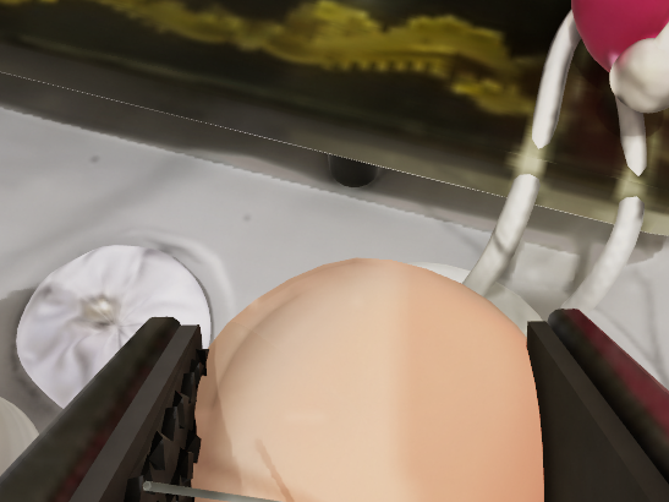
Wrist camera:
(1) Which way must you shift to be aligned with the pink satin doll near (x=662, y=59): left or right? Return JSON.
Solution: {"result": "right"}
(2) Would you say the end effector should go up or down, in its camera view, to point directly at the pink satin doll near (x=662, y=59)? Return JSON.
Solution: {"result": "up"}
